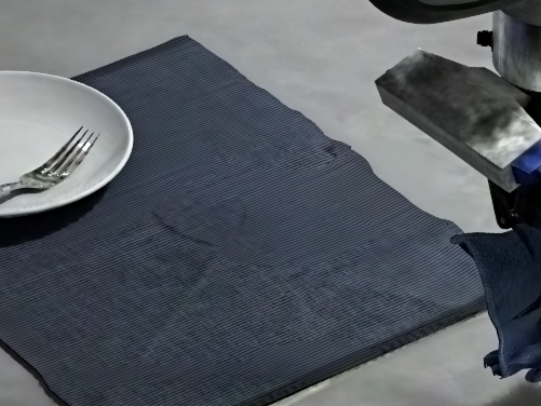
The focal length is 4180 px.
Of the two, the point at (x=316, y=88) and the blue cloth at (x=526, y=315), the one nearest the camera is the blue cloth at (x=526, y=315).
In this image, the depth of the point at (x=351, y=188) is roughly 2.9 metres.
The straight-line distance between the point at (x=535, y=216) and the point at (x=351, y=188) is 0.3 metres.
